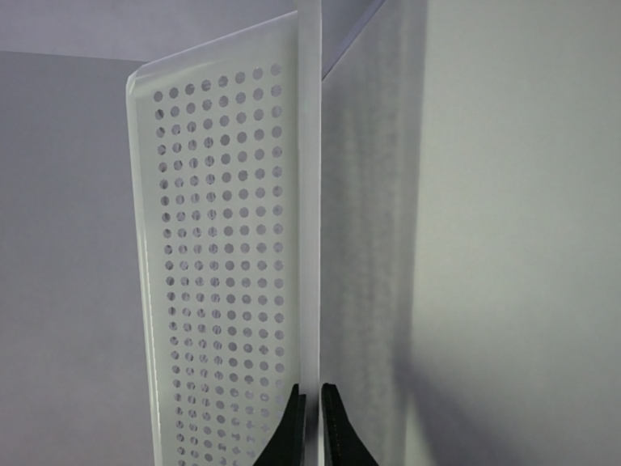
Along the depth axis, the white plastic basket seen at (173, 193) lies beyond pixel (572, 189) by 7.6 centimeters.
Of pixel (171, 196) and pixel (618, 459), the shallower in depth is pixel (618, 459).
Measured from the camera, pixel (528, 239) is 8.2 centimeters away.
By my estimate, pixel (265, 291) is 14.5 centimeters from the camera.
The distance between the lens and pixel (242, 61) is 13.2 centimeters.
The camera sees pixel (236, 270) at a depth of 14.6 centimeters.
